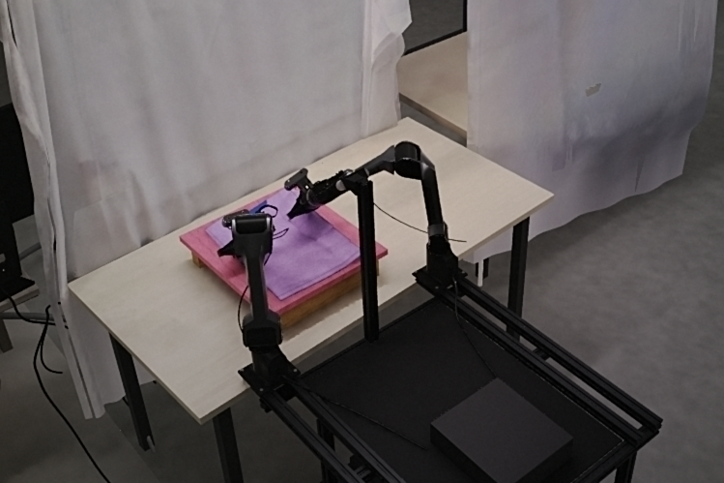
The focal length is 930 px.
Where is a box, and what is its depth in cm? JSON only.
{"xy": [524, 440], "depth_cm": 217.4}
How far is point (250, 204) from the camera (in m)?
2.90
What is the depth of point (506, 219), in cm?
299.7
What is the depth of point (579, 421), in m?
2.31
